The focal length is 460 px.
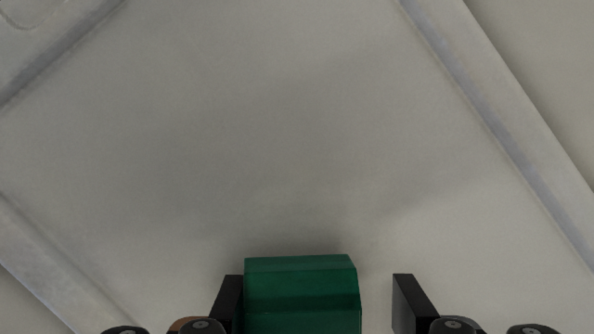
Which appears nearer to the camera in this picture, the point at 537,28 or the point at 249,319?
the point at 249,319

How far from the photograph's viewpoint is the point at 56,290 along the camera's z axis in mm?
173

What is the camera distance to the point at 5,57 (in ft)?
0.513

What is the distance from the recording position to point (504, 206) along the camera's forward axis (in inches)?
7.57

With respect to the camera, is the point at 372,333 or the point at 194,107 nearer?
the point at 194,107

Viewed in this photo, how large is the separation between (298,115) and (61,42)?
87mm

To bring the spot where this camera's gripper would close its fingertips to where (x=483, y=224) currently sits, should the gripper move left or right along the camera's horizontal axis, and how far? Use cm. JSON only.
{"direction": "right", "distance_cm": 7.0}

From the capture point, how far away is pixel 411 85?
0.587ft

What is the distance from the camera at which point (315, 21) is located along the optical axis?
6.72 inches

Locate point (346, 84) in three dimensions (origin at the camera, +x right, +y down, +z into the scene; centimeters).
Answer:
(1.9, -3.2, 17.6)

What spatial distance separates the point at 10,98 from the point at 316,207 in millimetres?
119

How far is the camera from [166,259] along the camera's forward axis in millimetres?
181

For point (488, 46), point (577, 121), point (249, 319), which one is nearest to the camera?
point (249, 319)

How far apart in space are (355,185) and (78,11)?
11.8 cm

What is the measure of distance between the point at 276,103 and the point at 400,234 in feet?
0.243

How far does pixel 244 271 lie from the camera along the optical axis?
0.160m

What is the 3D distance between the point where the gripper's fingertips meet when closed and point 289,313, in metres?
0.025

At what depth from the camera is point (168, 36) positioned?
16.6 cm

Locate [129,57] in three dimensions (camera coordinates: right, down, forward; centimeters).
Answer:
(-6.1, -4.0, 16.6)

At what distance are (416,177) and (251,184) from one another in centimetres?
6.6

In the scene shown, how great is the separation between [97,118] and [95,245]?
49 mm

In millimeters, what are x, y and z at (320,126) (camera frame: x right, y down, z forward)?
(9, -16, 178)

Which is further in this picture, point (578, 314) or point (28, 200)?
point (578, 314)

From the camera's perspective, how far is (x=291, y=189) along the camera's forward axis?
18.1 centimetres

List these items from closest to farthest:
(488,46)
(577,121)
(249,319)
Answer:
(249,319), (488,46), (577,121)

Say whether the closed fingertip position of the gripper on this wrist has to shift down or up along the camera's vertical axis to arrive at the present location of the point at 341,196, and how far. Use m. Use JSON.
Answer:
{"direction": "up", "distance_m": 0.039}

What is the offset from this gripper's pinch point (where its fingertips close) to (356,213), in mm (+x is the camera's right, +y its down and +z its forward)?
(16, -31, 11)
